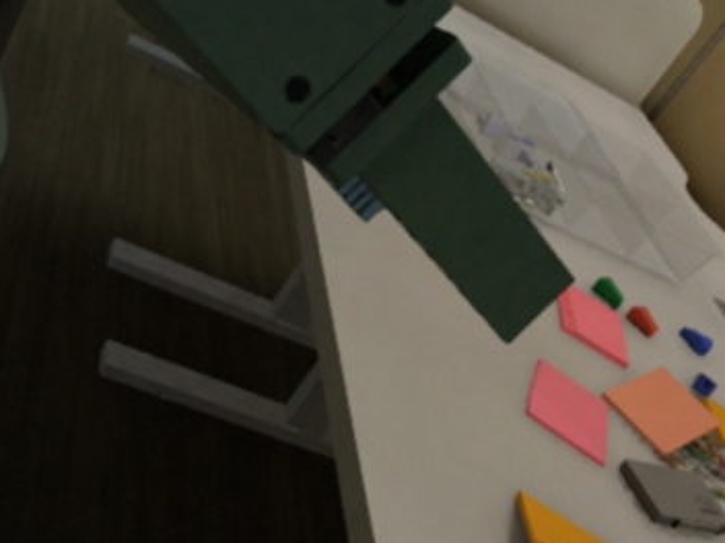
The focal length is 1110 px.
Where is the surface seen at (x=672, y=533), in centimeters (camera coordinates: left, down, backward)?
(-24.3, 20.6, -87.2)

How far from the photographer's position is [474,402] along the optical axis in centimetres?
86.0

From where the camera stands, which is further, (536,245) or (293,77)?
(536,245)

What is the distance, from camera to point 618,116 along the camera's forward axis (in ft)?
6.266

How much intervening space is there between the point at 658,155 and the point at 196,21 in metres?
1.734

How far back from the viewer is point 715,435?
3.523ft

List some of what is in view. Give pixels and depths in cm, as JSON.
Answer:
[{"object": "grey stamp pad case", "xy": [666, 494], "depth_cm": 89.0}, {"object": "clear plastic container", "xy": [614, 192], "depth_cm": 139.7}]

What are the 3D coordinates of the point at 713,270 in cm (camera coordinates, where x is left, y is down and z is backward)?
(-46.8, -0.1, -150.6)

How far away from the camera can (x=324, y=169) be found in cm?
22.3

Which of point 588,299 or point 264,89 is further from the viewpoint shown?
point 588,299

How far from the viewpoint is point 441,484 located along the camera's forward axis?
0.746m

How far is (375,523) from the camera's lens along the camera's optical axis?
0.673 metres

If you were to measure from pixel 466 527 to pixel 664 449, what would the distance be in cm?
31.0

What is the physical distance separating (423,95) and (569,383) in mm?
776

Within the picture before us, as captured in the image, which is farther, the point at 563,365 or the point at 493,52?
the point at 493,52

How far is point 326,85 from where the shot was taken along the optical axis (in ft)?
0.689

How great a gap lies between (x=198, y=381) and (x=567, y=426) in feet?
4.130

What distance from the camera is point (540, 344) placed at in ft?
3.320
